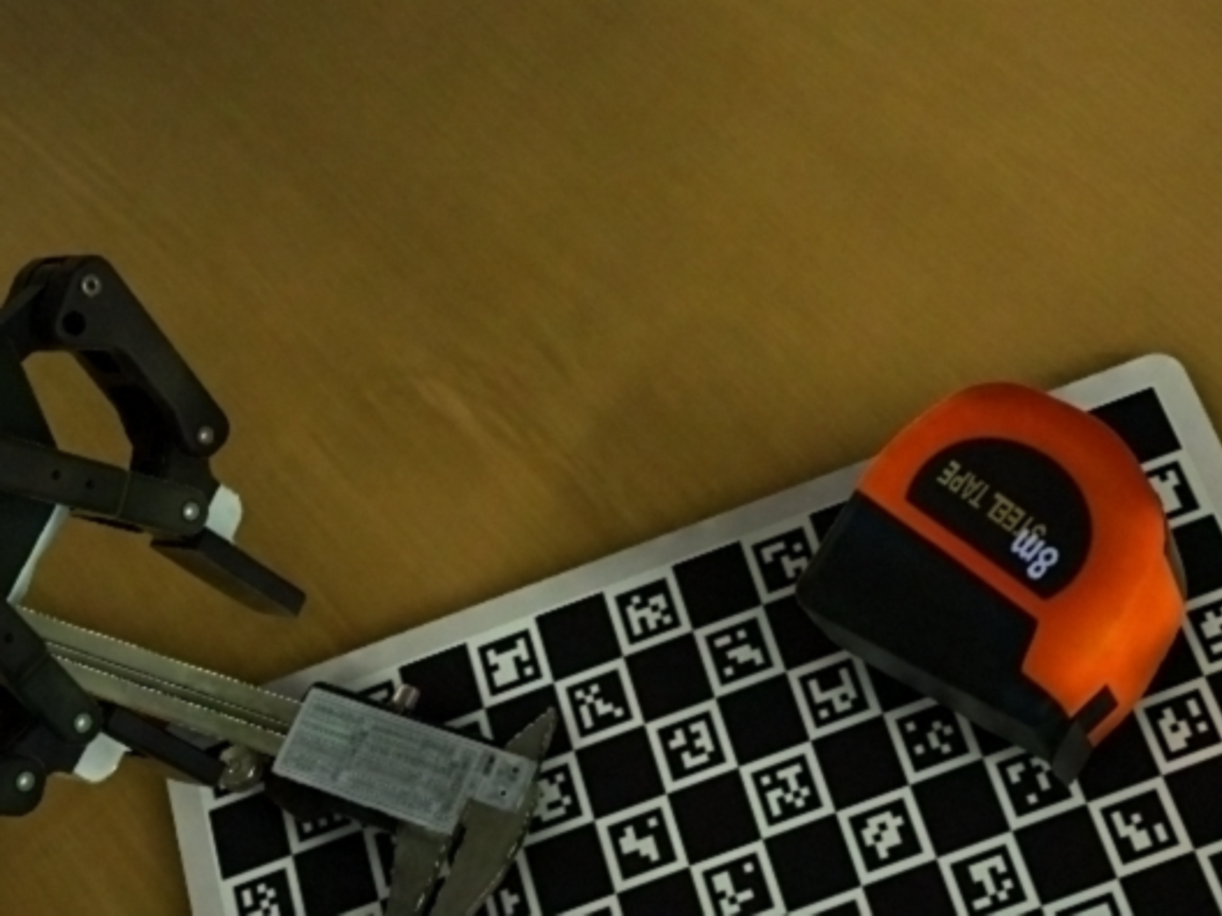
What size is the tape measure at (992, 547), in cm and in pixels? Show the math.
Physical span ~ 8.7 cm
Edge pixels: (867, 469), (1165, 655)
Span in pixels = sqrt((1165 - 867)**2 + (655 - 469)**2) = 351 px
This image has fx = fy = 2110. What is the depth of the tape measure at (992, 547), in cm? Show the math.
Depth = focal length * physical span / span in pixels = 2110 * 8.7 / 351 = 52.3 cm
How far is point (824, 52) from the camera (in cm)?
64.9
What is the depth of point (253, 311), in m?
0.646
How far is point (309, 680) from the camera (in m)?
0.582
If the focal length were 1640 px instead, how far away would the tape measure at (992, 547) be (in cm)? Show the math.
Depth = focal length * physical span / span in pixels = 1640 * 8.7 / 351 = 40.6 cm
